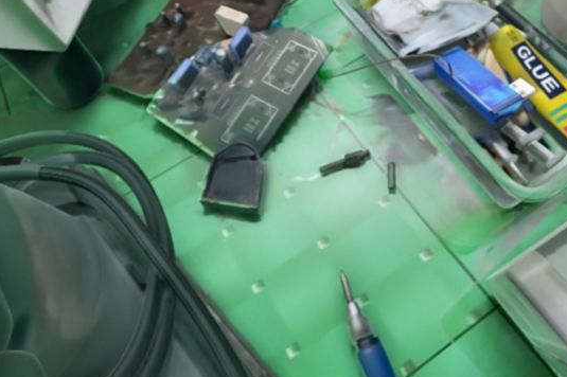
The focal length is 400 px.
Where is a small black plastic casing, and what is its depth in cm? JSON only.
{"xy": [241, 193], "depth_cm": 23.4}
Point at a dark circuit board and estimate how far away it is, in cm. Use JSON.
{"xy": [255, 65], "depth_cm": 26.4}
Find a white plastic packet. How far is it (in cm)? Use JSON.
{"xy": [419, 24], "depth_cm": 24.5}
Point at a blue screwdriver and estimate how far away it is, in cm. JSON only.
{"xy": [365, 344], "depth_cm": 18.5}
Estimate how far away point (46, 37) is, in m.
0.223
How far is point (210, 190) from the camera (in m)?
0.238
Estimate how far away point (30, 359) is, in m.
0.106
